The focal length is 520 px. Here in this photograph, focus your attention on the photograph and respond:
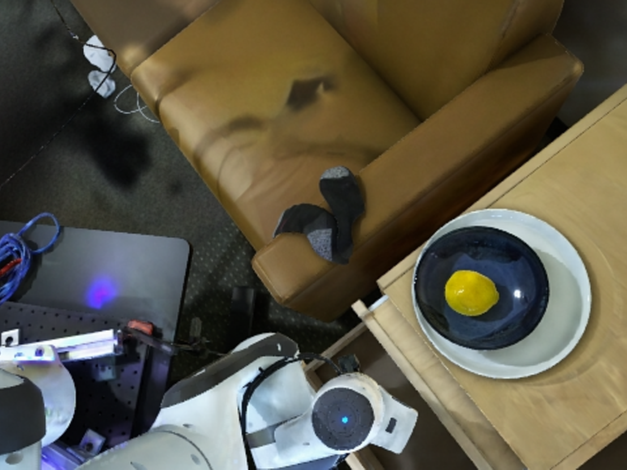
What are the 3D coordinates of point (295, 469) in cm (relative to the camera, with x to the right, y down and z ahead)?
(-2.1, 28.1, 61.8)

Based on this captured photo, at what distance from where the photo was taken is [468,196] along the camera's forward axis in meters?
1.24

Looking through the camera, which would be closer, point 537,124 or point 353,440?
point 353,440

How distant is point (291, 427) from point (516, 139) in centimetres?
74.9

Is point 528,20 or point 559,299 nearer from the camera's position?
point 559,299

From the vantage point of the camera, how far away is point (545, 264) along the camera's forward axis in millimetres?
820

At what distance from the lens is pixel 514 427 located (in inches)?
30.82

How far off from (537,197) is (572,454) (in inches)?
15.45

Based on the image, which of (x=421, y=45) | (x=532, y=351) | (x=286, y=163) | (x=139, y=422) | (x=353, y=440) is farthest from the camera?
(x=286, y=163)

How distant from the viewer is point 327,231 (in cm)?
92.8

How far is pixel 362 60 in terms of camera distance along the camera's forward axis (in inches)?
50.77

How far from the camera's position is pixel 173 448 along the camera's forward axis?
40.5cm

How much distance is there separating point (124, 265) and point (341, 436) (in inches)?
21.99

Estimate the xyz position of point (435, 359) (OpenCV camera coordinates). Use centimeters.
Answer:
(20.2, 20.6, 85.8)

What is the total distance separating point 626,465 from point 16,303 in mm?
1133

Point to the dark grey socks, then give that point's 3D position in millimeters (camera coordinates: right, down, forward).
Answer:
(337, 179), at (43, -100, 935)

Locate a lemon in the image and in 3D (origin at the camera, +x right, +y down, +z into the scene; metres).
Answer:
[465,291], at (0.224, 0.084, 0.765)

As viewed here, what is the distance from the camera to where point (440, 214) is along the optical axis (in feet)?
3.95

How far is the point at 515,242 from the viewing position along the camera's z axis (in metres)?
0.78
